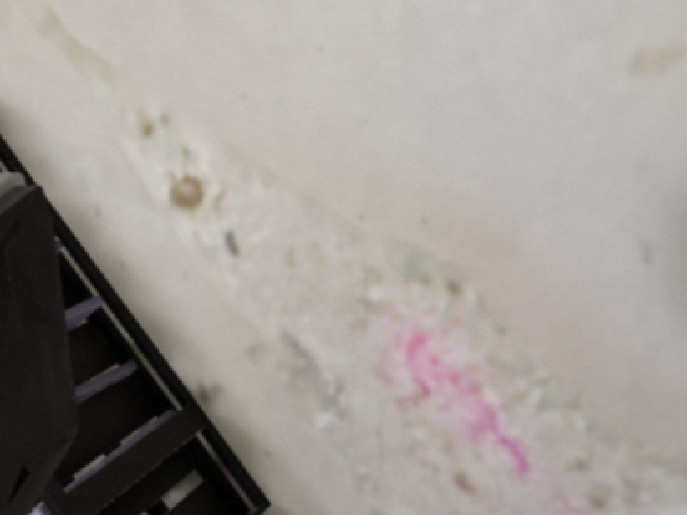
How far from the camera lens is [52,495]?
17.9 cm

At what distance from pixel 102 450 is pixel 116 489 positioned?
0.051 feet

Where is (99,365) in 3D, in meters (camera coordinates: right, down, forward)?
(-0.059, 0.026, 0.217)

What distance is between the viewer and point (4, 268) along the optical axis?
0.219 ft

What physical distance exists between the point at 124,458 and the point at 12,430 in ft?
0.439

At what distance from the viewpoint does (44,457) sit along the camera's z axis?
74 mm

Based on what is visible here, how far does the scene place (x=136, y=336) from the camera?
0.220 m

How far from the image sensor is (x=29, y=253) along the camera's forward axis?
7.2 cm

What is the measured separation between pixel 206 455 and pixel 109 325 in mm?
40

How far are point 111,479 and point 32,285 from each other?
5.10 inches

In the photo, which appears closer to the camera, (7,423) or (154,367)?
(7,423)

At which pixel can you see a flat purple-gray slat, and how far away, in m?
(87, 390), 0.205 m

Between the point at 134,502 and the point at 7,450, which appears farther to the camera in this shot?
the point at 134,502

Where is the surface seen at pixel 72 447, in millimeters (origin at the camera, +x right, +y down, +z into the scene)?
(-60, 42, 199)

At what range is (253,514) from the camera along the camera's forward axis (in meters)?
0.214

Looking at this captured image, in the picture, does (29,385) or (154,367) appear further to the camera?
(154,367)

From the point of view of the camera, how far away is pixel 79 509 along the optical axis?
0.182 m

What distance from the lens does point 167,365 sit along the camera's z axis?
22.1 cm
